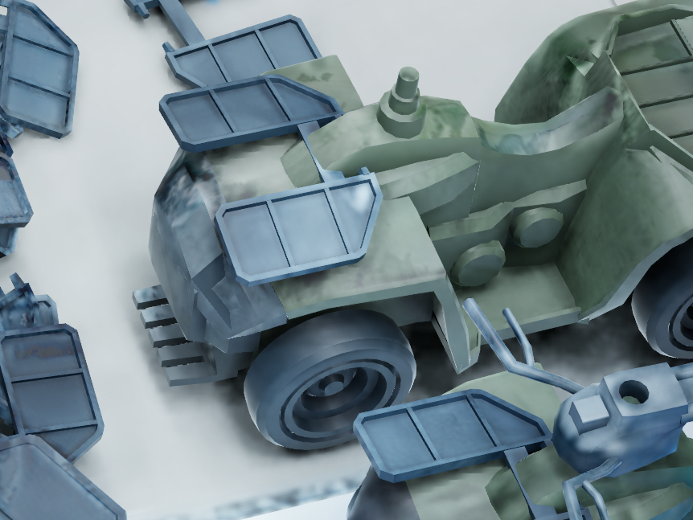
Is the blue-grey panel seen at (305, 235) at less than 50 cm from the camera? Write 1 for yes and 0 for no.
0
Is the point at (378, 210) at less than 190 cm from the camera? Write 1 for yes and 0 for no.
1
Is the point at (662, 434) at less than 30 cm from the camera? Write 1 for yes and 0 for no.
0
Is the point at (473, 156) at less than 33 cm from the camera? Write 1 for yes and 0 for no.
0
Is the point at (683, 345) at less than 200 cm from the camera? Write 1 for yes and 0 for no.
1
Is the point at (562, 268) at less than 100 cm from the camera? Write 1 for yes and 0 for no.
1
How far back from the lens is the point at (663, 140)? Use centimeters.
78.9 cm
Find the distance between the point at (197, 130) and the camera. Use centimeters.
77.2 cm
